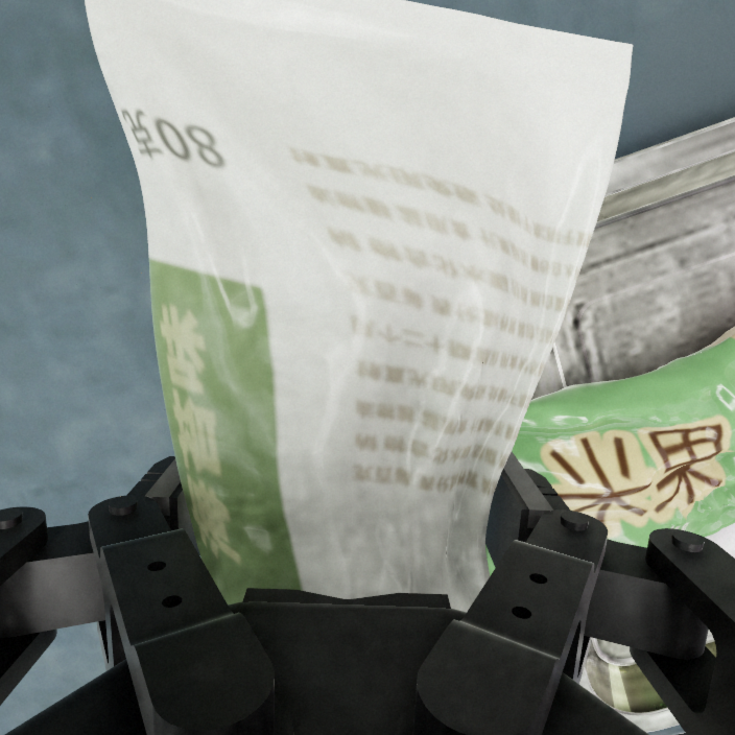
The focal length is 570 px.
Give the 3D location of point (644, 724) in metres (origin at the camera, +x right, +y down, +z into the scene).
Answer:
(0.125, 0.161, 0.254)

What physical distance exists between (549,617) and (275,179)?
8.3 centimetres

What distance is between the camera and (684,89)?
0.711 ft

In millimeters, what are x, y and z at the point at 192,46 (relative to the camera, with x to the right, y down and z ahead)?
(-35, -64, 113)

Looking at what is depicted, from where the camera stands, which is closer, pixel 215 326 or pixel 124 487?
pixel 215 326

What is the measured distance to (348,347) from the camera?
10.1cm

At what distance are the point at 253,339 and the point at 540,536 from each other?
63mm

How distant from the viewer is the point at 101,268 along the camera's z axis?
22.7 cm

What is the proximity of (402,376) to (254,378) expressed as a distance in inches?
1.09

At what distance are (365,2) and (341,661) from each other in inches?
4.73

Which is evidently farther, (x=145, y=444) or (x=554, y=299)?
(x=145, y=444)

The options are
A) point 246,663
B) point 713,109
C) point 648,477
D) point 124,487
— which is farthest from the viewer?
point 124,487

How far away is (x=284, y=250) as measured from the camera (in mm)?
102

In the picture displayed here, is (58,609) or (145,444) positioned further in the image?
(145,444)

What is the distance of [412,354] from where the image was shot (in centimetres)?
10.7

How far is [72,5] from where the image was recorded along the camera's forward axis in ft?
0.68

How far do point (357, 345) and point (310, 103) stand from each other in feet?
0.17

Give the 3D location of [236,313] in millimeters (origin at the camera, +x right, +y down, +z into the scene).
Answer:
(-24, -10, 103)

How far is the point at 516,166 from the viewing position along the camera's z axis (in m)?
0.12

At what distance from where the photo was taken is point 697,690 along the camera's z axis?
0.307ft

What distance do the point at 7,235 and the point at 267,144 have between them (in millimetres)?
171

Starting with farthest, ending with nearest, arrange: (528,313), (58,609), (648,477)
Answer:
(648,477) → (528,313) → (58,609)

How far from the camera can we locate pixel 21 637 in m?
0.10
